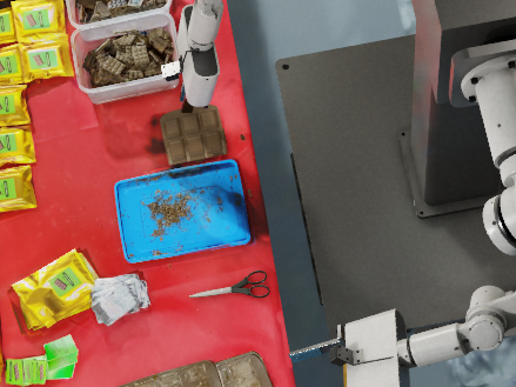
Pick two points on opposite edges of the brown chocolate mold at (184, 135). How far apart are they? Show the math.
True size ≈ 11.1 cm
Edge pixels: (163, 140), (223, 128)
Size in the image = √((223 - 163)² + (140 - 128)²) = 61 px
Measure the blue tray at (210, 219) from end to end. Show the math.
True size ≈ 23.2 cm
Edge pixels: (117, 223), (244, 200)
Size in the image = √((244 - 117)² + (223 - 200)²) = 129 px
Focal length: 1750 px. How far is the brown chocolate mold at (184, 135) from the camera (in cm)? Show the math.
Depth = focal length · true size / size in the image = 1750 · 11.1 / 61 = 318.4 cm
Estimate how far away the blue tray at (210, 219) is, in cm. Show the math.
Depth = focal length · true size / size in the image = 1750 · 23.2 / 129 = 314.7 cm
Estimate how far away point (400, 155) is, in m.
3.203
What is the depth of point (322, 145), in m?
3.220
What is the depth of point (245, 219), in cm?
312.5
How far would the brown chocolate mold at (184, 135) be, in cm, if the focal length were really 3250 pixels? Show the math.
Depth = focal length · true size / size in the image = 3250 · 11.1 / 61 = 591.4 cm
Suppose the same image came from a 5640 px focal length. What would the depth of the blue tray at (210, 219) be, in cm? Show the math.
Depth = focal length · true size / size in the image = 5640 · 23.2 / 129 = 1014.3 cm
